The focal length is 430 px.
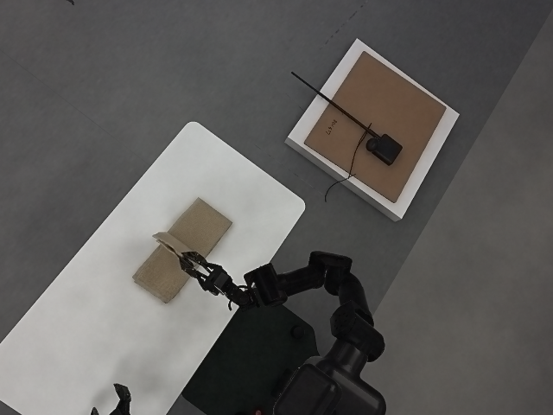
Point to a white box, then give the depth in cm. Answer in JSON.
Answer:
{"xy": [404, 199], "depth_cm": 268.7}

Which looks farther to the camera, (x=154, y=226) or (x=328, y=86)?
(x=328, y=86)

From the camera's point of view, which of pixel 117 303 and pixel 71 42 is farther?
pixel 71 42

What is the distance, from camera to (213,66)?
2723 mm

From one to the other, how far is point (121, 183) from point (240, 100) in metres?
0.88

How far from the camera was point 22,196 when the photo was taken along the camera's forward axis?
91.63 inches

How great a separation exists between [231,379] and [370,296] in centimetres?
99.7

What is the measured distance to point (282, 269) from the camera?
2530 millimetres

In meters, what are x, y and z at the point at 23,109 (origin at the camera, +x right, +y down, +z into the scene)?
(-1.405, -0.546, 2.428)

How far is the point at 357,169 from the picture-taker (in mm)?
2653

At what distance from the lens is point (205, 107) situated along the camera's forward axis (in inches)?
104.36

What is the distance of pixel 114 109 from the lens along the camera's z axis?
2.53m

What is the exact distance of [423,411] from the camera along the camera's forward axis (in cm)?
251.6

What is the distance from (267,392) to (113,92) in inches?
73.62

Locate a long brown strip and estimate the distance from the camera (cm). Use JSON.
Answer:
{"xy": [187, 235], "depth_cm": 163.3}

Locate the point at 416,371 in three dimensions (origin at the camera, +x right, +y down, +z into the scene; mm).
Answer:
(831, 969, 2560)

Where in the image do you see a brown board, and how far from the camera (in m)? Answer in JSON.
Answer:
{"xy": [404, 112], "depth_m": 2.815}

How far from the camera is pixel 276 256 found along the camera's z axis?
2.54m

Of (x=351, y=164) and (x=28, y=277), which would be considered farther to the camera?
(x=351, y=164)

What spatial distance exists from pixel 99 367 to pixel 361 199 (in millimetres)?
1779
